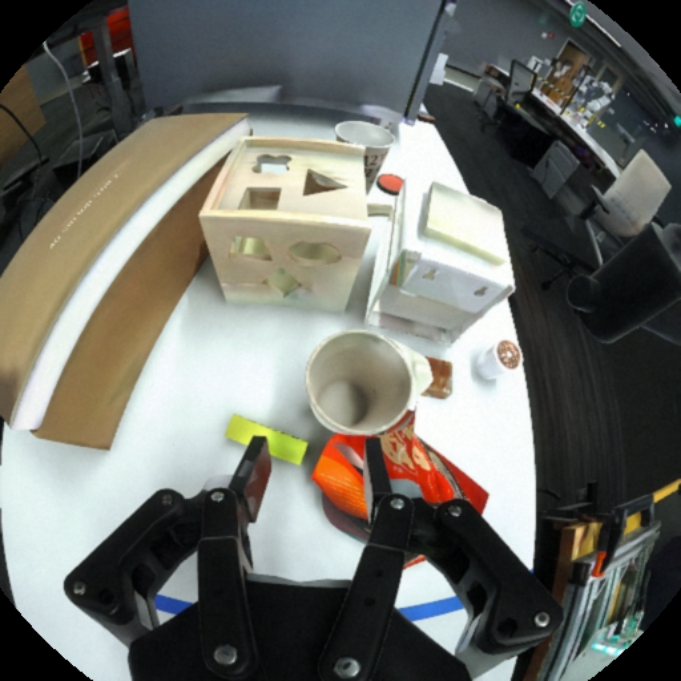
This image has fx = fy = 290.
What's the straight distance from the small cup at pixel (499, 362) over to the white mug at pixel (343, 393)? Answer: 18.3 cm
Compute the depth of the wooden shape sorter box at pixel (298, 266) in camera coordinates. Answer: 26.7 cm
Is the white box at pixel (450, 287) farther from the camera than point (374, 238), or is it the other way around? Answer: Point (374, 238)
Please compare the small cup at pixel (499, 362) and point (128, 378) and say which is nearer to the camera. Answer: Point (128, 378)
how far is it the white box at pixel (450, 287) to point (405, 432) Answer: 13.2 cm
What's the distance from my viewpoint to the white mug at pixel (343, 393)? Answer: 30.5 cm
